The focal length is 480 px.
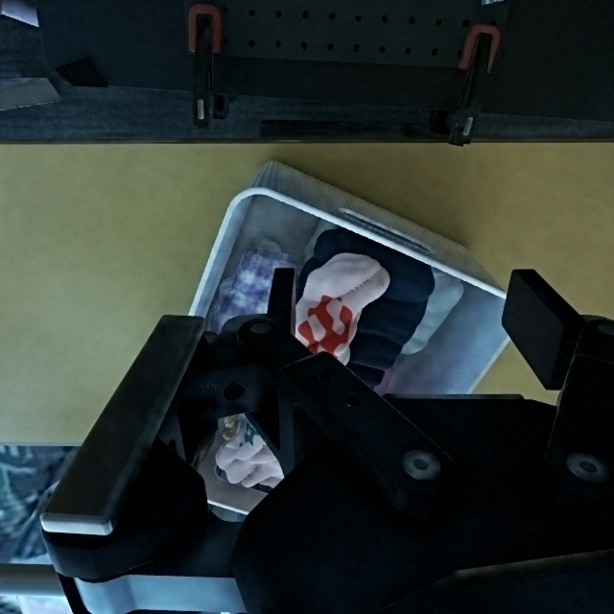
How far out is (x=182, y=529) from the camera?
0.241 ft

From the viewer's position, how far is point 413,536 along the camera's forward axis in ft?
0.232

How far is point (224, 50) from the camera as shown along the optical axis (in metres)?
0.466

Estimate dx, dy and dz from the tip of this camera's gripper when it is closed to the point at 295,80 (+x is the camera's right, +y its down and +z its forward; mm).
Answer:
(-44, -223, 317)

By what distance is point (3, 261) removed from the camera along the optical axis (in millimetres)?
607

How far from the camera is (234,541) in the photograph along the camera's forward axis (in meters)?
0.077

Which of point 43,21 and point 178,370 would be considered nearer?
point 178,370

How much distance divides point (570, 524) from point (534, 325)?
80mm

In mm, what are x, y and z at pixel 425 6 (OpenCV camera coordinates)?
(110, -280, 447)

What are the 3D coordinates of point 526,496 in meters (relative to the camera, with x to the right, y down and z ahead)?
(0.035, 0.031, 0.077)

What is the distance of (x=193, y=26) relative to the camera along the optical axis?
17.77 inches

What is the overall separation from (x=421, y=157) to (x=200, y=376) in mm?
486

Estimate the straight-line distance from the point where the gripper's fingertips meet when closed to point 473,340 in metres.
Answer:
0.369

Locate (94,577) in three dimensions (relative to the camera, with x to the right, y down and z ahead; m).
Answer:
(-0.031, 0.040, 0.071)

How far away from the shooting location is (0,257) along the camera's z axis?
0.604 m

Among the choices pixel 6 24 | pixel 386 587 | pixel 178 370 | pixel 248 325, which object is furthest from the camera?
pixel 6 24

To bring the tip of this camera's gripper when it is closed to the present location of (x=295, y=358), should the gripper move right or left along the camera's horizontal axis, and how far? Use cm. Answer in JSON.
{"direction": "left", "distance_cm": 3.5}

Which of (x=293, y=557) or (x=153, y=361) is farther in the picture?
(x=153, y=361)

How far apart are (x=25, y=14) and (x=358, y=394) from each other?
1.212 m

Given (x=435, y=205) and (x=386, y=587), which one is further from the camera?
(x=435, y=205)

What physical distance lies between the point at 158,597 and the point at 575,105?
1.890 ft

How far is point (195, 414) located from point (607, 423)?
0.087 m

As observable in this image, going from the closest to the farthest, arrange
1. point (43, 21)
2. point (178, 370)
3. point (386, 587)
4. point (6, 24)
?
point (386, 587) < point (178, 370) < point (43, 21) < point (6, 24)

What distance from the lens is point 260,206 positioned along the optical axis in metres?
0.562

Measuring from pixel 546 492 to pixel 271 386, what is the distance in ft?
0.221

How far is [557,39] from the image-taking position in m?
0.469

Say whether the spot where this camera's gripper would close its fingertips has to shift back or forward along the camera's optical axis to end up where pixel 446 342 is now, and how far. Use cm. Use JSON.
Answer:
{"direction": "forward", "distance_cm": 38.8}
